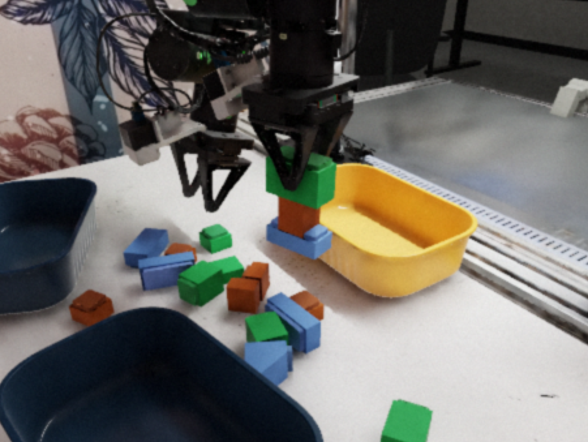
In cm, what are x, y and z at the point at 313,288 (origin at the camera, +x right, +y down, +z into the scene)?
(2.3, 7.9, 62.2)

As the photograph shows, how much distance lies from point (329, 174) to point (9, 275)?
341mm

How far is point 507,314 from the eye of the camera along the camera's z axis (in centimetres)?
57.6

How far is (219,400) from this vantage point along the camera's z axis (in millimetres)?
456

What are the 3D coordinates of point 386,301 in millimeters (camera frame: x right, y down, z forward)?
(103, 91, 598)

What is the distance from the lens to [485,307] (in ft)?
1.929

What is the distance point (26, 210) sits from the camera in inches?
29.77

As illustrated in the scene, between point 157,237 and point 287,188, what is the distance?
234 mm

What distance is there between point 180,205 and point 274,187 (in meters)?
0.314

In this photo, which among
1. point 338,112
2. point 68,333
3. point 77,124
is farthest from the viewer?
point 77,124

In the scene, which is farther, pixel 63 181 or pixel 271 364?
pixel 63 181

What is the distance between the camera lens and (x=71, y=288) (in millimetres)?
603

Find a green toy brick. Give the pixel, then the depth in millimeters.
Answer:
[322,172], 512 millimeters

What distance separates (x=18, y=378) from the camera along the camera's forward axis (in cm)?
41.4

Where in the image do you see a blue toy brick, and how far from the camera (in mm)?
(307, 340), 516 mm

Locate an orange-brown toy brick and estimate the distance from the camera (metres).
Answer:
[97,305], 0.562 metres

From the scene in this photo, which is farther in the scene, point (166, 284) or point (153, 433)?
point (166, 284)

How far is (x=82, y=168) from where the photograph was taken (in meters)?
0.955

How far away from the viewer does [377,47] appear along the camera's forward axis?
2.365 meters

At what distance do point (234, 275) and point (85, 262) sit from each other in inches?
7.92
